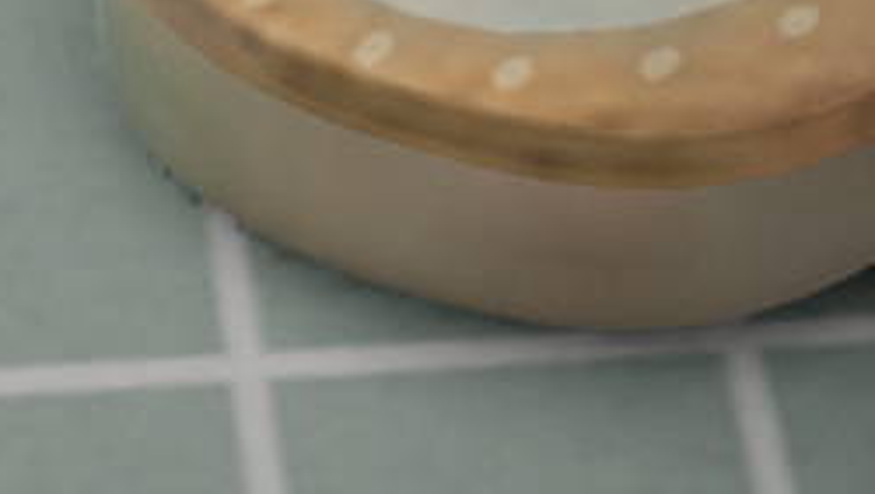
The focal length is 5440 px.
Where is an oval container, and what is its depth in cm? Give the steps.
Position in the image: (334, 190)
Endpoints: (105, 64), (849, 276)
Span in pixels = √((849 − 105)² + (276 − 64)²) = 774 px
True span ≈ 6.1 cm
Distance = focal length × true span ÷ span in pixels = 5440 × 6.1 ÷ 774 = 42.9 cm
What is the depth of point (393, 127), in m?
0.412
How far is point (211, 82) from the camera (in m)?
0.422
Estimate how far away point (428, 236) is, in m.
0.419
